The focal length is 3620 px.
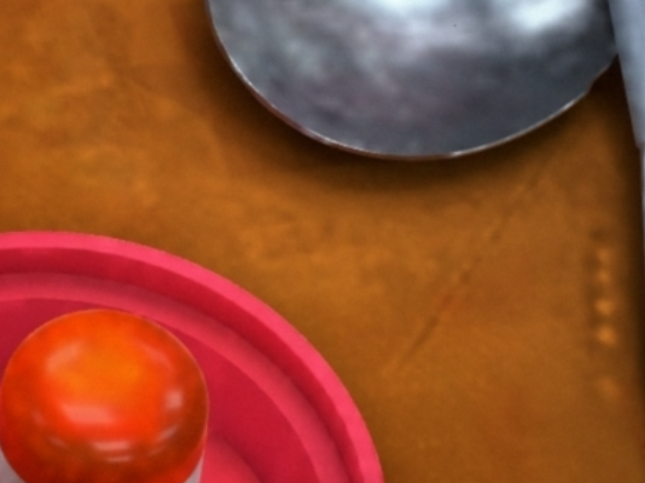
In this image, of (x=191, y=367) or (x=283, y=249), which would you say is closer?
(x=191, y=367)

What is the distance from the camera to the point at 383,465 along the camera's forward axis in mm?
563

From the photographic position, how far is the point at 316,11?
0.61 m

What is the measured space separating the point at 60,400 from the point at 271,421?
0.07 m

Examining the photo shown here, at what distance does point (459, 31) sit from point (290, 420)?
10.3 centimetres

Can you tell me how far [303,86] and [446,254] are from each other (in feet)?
0.12

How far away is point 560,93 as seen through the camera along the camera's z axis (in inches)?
23.88

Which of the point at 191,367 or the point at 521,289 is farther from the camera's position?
the point at 521,289

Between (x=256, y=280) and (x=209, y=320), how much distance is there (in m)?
0.03

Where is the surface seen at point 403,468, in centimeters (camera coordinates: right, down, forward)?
(1.3, 3.5, 56.4)

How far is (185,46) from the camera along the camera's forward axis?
60.8cm

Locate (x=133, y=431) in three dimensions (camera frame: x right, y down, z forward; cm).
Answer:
(-2.5, 2.6, 48.6)

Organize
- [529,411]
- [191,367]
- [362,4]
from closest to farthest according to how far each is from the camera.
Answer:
[191,367] < [529,411] < [362,4]

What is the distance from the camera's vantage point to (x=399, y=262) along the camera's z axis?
23.16 inches

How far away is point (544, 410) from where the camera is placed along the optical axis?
22.66 inches

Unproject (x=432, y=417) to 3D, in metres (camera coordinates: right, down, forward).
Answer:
(0.017, 0.028, 0.571)

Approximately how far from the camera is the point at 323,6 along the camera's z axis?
61.0 cm

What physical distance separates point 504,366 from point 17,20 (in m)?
0.10

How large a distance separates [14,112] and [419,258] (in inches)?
2.78

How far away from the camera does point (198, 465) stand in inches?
19.59

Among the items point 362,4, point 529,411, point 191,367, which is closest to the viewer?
point 191,367

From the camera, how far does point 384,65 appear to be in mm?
608
